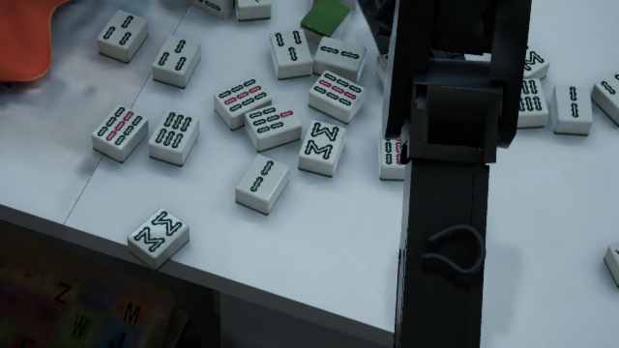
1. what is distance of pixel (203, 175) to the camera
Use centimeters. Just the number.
115.4
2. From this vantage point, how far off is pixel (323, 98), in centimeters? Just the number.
118.5
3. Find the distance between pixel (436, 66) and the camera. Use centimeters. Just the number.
84.7
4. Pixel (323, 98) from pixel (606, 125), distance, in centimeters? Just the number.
26.6
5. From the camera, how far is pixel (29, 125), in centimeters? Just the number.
117.9
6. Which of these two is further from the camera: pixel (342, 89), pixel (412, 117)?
pixel (342, 89)
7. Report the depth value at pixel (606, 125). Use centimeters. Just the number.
120.9
